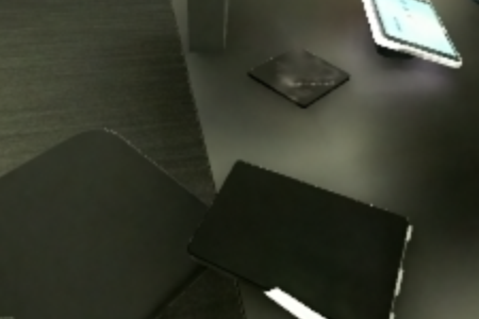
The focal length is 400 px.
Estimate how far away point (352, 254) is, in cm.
49.2
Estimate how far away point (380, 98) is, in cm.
74.1
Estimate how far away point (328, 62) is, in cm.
78.8
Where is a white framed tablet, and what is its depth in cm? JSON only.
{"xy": [420, 26], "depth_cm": 83.4}
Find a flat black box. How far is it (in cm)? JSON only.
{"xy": [303, 264], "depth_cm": 47.5}
